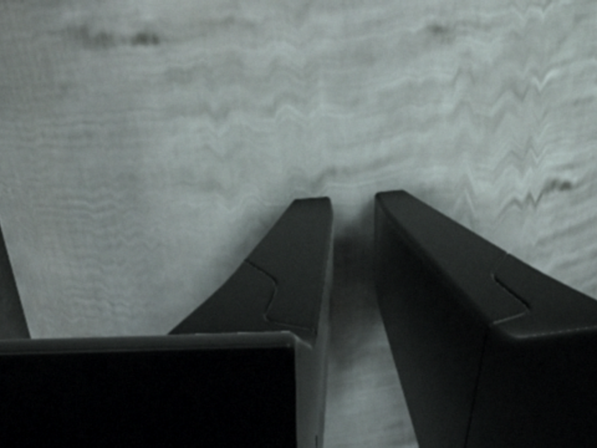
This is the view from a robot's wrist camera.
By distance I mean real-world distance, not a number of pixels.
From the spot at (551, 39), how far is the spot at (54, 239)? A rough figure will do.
about 9 cm
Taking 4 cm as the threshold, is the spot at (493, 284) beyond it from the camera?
yes
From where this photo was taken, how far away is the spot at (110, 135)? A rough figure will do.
about 10 cm
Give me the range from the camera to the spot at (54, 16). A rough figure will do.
about 9 cm
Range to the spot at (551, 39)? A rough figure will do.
about 11 cm
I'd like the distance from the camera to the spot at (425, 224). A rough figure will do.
about 9 cm
